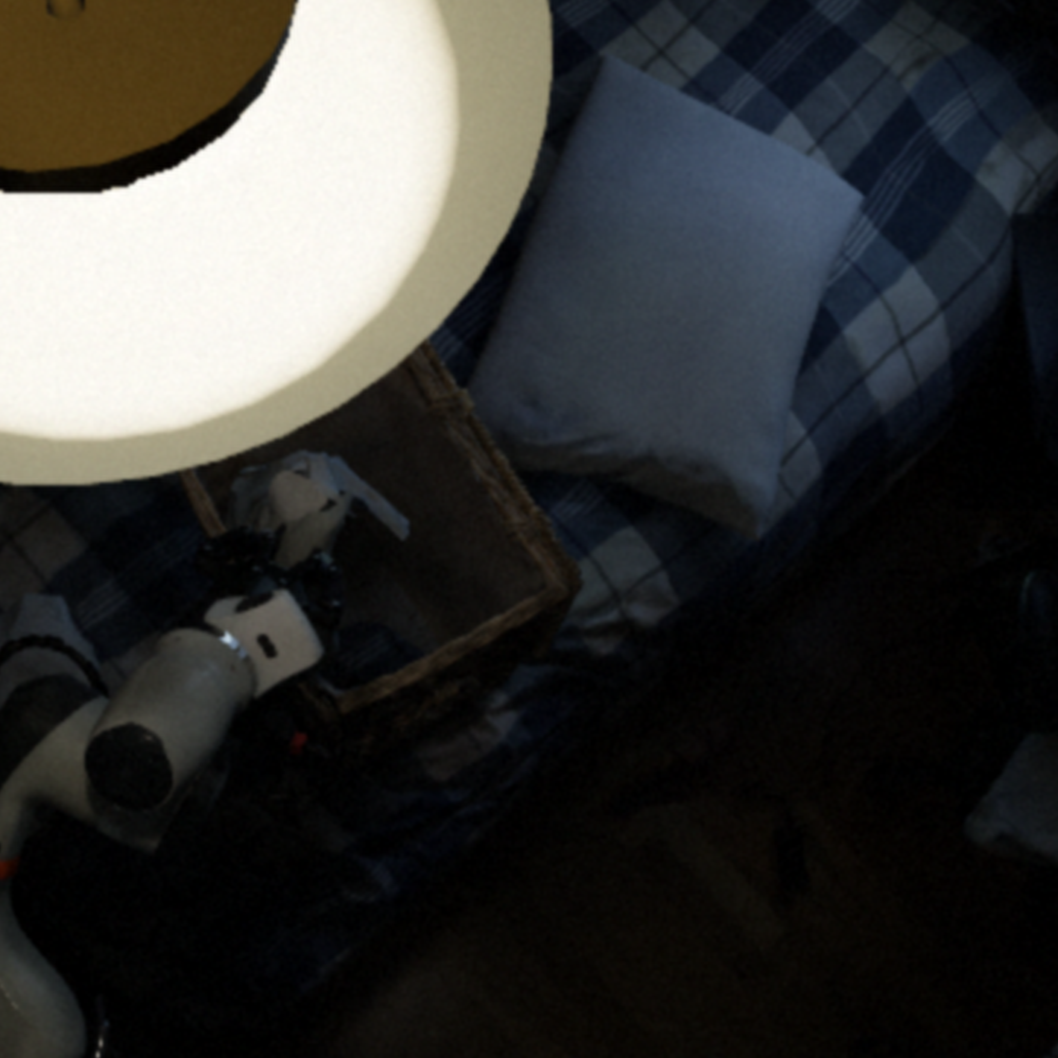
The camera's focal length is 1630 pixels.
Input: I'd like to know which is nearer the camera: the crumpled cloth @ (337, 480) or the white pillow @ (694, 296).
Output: crumpled cloth
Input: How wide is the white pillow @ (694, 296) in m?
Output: 0.44
